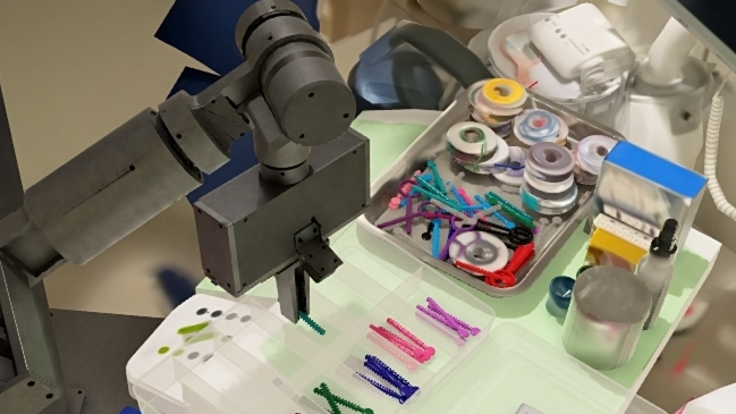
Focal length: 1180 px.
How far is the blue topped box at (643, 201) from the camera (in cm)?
124.8
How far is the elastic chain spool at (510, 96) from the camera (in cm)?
135.6
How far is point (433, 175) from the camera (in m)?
1.307
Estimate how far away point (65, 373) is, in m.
1.830
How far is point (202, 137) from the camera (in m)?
0.861
